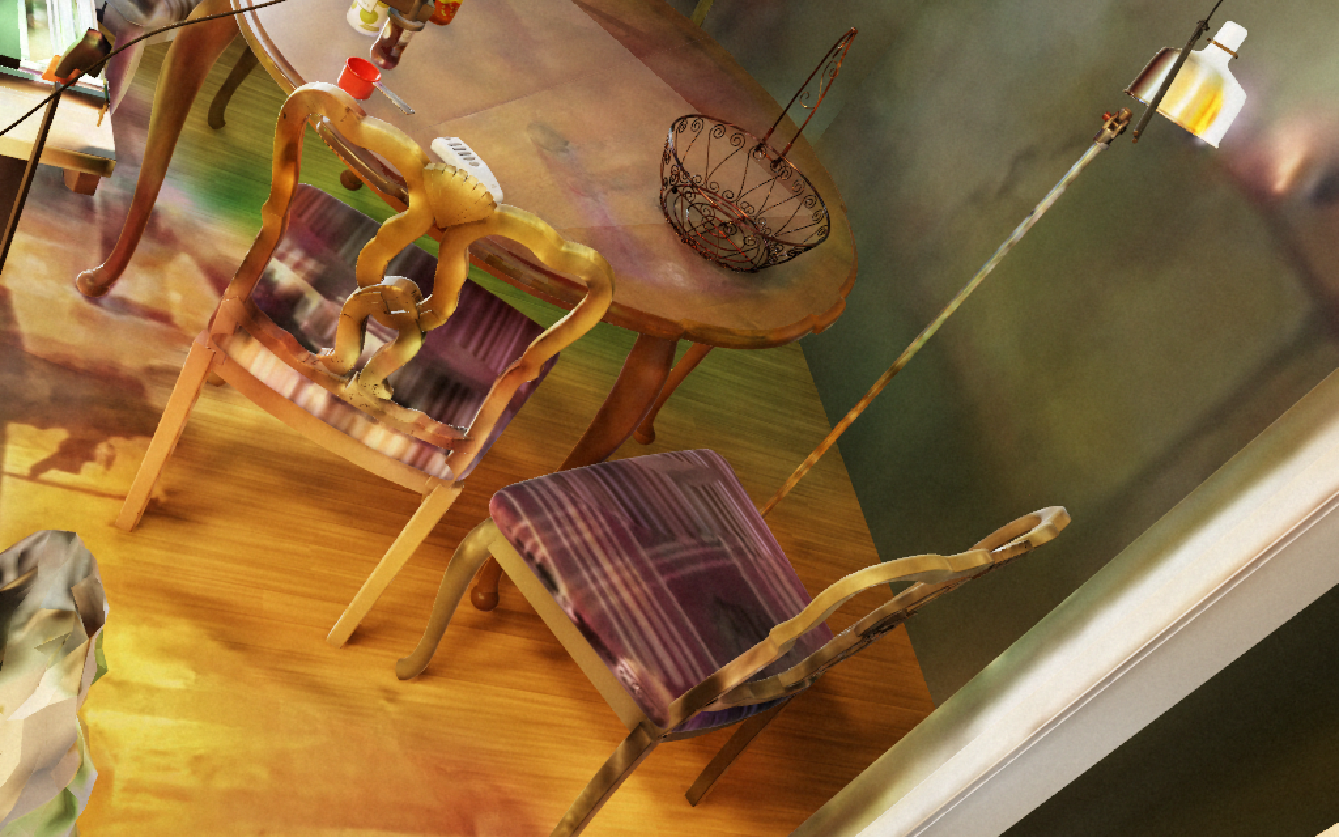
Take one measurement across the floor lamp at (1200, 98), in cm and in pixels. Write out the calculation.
Actual size ≈ 18.9 cm
Edge pixels: (1160, 50), (1226, 129)
Size in pixels = √((1226 − 1160)² + (129 − 50)²) = 103 px
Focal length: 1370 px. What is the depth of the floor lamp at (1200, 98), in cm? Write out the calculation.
Depth = focal length × actual size / size in pixels = 1370 × 18.9 / 103 = 251.4 cm
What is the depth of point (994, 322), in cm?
309.1
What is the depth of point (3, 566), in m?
1.278
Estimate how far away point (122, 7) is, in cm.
233.0
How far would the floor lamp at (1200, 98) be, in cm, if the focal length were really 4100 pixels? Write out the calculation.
Depth = focal length × actual size / size in pixels = 4100 × 18.9 / 103 = 752.3 cm
